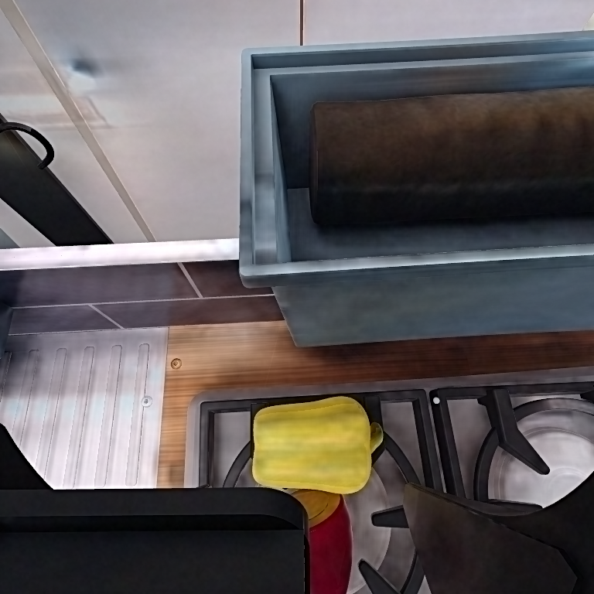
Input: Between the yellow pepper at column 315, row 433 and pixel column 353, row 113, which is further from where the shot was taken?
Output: The yellow pepper at column 315, row 433
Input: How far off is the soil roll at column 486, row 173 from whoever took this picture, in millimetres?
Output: 146 millimetres
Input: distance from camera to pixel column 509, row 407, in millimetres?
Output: 217 millimetres
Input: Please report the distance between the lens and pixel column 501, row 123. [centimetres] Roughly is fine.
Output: 14 centimetres
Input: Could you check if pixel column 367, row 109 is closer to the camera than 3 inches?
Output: No
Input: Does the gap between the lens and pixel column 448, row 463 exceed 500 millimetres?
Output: No
